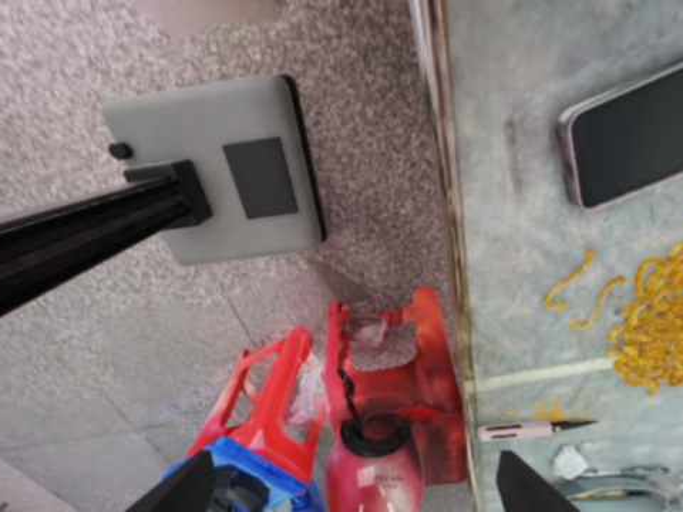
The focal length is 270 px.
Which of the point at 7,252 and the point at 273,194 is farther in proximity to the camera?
the point at 273,194

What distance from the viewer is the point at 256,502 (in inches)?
32.65

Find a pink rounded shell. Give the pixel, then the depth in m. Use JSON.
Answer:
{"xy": [383, 475], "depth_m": 0.605}

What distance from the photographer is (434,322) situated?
94.9 centimetres

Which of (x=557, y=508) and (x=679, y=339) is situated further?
(x=679, y=339)

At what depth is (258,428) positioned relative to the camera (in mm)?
910

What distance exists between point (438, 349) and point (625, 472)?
51.6 cm

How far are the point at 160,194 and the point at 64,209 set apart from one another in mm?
201

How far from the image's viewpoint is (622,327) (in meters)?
0.25

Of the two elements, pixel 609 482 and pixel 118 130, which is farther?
pixel 118 130

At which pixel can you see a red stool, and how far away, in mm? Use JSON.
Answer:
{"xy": [282, 454], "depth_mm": 921}

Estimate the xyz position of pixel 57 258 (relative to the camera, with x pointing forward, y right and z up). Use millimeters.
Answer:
(436, -408, -2)

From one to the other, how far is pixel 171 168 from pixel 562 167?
0.75 m

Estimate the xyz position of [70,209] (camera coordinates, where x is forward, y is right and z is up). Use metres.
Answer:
(0.461, -0.413, 0.073)

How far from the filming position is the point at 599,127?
0.17 metres

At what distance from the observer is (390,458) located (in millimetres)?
631

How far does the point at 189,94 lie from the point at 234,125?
11.4 cm

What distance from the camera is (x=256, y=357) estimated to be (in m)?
1.18

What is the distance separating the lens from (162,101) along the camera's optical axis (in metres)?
0.69
